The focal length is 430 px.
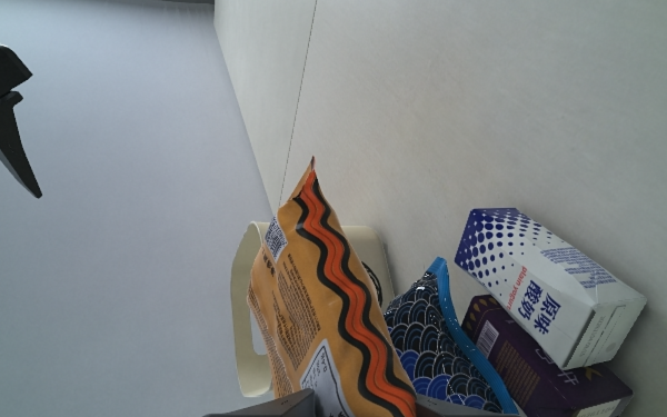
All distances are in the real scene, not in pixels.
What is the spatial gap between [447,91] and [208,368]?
1.837 ft

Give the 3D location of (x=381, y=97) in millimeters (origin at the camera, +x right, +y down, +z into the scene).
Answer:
(56, -129, 499)

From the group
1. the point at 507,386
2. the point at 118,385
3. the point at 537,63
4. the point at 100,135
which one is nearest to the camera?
the point at 507,386

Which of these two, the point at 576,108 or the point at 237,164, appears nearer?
the point at 576,108

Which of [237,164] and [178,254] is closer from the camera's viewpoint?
[178,254]

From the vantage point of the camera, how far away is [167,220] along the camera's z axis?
0.94 meters

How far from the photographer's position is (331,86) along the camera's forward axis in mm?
643

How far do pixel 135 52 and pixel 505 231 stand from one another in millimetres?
1681

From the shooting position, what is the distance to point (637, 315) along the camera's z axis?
228 mm

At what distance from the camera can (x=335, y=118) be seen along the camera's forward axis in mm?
634

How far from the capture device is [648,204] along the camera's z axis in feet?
0.75

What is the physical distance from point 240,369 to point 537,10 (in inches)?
21.63

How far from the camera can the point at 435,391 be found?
27.2cm

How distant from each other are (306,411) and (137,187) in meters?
0.95

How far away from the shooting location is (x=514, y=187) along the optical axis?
31.4 cm

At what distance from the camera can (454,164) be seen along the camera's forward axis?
1.242 ft

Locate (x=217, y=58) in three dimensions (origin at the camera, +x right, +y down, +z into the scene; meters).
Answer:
(-0.453, -0.585, 1.686)
